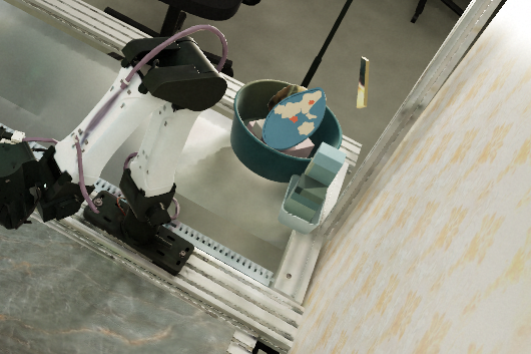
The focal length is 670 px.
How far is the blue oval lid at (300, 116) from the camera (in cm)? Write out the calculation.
True size ≈ 14.1 cm
Edges: (262, 136), (325, 104)
Apparent size = √((325 - 262)² + (136 - 104)²) = 71 px
Distance from the camera = focal length · true size / apparent size = 670 · 14.1 / 71 = 133.1 cm
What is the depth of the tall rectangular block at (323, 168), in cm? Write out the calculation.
True size ≈ 7.3 cm
Edges: (317, 180), (334, 147)
Apparent size = √((334 - 317)² + (180 - 147)²) = 37 px
Distance from the camera = focal length · true size / apparent size = 670 · 7.3 / 37 = 132.2 cm
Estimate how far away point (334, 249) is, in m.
1.219
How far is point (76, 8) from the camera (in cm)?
165.5
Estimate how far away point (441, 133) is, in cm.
90.1
